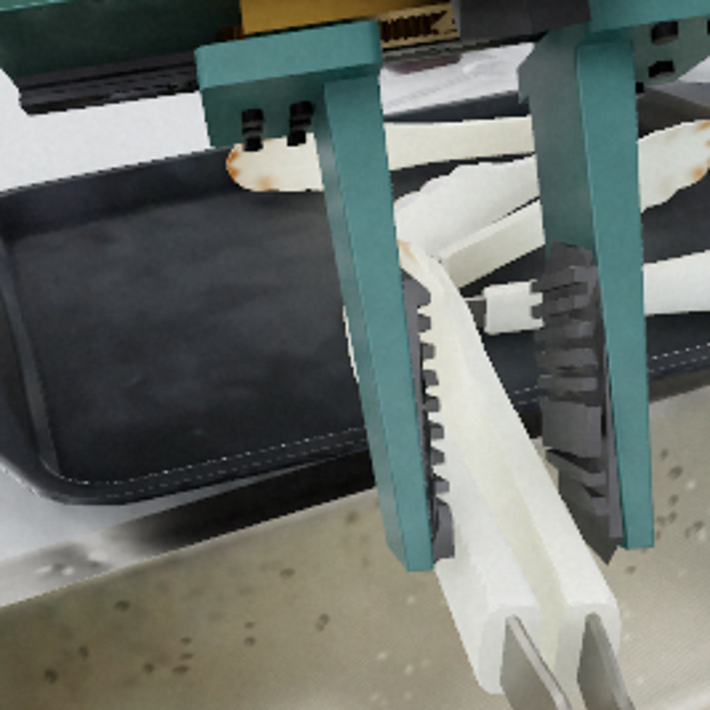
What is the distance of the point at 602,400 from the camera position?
155 mm

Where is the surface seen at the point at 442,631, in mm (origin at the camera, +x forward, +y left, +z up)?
(355, -30, -100)

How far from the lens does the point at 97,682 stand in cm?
29.1

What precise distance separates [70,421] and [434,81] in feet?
1.444

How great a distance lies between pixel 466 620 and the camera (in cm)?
14.9

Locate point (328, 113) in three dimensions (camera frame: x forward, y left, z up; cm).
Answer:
(15.1, 0.5, 3.6)

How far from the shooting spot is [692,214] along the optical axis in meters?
0.477

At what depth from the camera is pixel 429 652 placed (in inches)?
14.03

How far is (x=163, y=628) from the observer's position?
29.5 cm

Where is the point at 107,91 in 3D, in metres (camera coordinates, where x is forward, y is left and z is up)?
(0.166, 0.043, 0.046)

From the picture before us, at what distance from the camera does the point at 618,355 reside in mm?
155

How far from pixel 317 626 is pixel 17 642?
0.103 meters

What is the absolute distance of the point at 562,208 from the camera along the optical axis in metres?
0.168

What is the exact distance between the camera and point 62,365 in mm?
364
